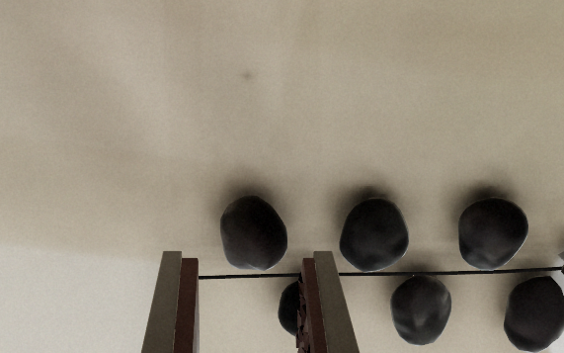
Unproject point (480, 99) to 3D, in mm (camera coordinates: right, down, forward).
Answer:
(35, -14, 201)

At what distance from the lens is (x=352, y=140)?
8.11 inches

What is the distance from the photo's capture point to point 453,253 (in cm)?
22.7

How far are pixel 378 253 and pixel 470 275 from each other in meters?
0.028

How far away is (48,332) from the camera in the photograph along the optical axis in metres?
0.238

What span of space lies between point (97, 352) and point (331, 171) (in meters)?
0.071

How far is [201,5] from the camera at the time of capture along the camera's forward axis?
0.186m

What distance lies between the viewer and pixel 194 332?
0.179m

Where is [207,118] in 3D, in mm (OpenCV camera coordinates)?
(-13, -11, 201)

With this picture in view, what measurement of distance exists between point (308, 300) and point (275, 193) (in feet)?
0.105

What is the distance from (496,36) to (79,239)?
0.294 ft

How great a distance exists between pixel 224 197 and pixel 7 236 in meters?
0.044

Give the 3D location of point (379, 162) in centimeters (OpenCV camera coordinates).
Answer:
(1.8, -0.3, 21.0)

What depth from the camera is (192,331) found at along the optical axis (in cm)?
17.8

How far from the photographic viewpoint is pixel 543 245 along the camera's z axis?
8.90 inches

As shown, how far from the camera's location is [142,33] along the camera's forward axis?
189 millimetres

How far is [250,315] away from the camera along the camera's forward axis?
23.7 cm

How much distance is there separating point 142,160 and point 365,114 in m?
0.042
